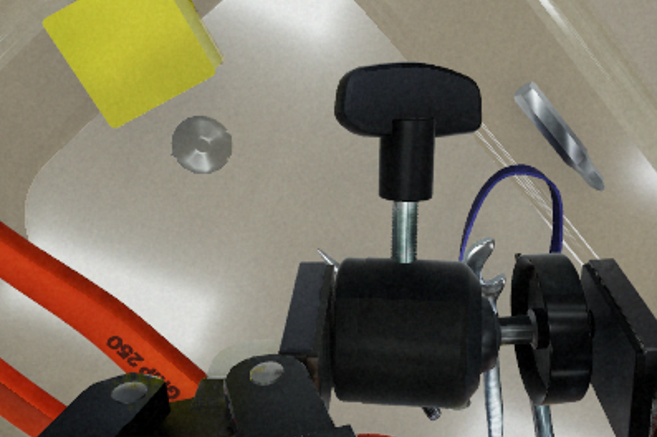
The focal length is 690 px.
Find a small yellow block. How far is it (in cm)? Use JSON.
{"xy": [118, 25], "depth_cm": 15.8}
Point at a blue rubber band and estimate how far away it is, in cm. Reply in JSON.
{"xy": [556, 235], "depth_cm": 20.4}
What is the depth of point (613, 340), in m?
0.124
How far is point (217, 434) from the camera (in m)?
0.097
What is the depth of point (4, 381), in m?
0.186
